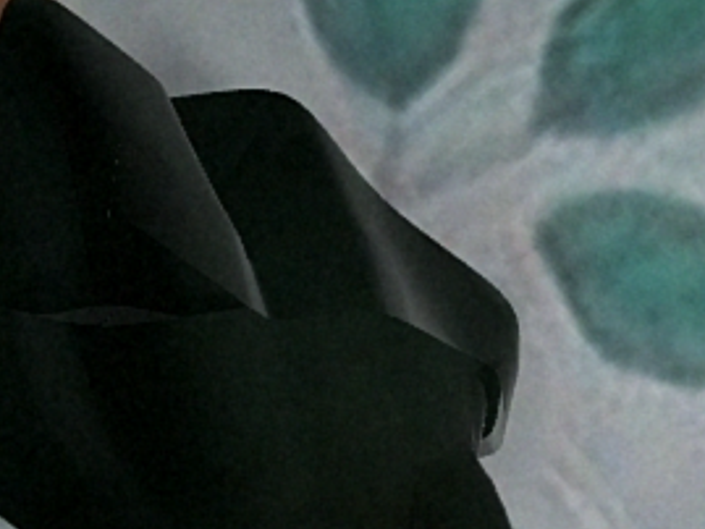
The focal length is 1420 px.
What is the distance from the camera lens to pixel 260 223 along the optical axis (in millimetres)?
140

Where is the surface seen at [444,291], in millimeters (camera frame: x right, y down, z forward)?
(10, 3, 150)

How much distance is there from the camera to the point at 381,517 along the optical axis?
0.426 ft

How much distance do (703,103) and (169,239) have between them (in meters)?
0.111

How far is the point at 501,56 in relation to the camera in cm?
20.7

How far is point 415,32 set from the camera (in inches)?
8.11

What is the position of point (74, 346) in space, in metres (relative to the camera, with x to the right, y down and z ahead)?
(-0.023, 0.007, 0.117)

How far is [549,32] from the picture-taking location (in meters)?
0.207

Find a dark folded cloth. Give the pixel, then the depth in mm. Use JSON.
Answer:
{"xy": [268, 527], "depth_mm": 125}

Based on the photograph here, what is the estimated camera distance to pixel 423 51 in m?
0.206

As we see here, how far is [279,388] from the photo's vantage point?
12.7 centimetres

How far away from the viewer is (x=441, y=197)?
210 millimetres
